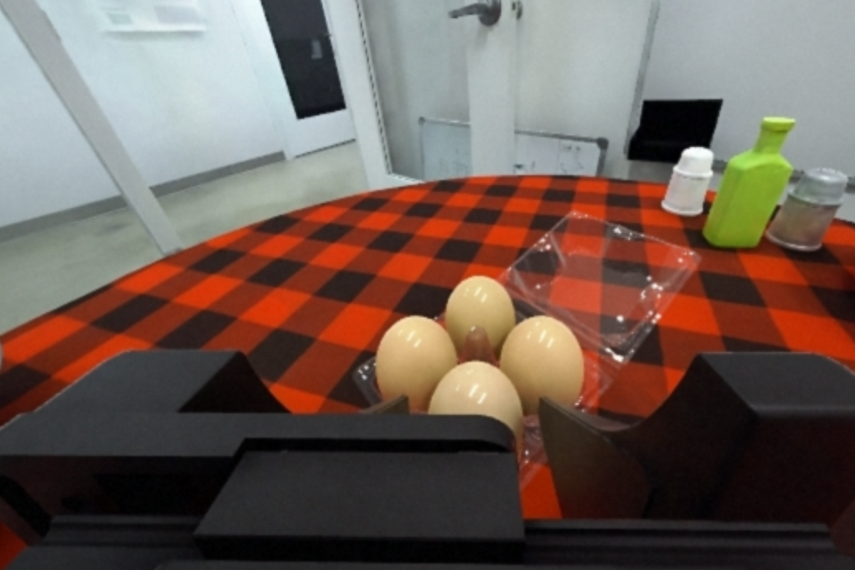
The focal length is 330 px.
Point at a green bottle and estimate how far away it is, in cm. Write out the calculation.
Pixel: (759, 195)
Opposite edges: (727, 247), (780, 117)
Span in pixels = sqrt((780 - 727)^2 + (247 - 117)^2) = 140 px
Physical span ≈ 12.0 cm
Distance from the camera = focal length * physical span / span in pixels = 330 * 12.0 / 140 = 28.3 cm
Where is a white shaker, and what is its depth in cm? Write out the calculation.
Pixel: (690, 202)
Opposite edges: (679, 214), (701, 147)
Span in pixels = sqrt((701 - 679)^2 + (214 - 147)^2) = 71 px
Physical span ≈ 7.6 cm
Distance from the camera = focal length * physical span / span in pixels = 330 * 7.6 / 71 = 35.3 cm
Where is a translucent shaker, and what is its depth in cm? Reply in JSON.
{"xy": [797, 213], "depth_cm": 30.9}
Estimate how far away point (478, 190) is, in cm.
47.9
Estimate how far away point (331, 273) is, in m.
0.323
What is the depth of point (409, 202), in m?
0.456
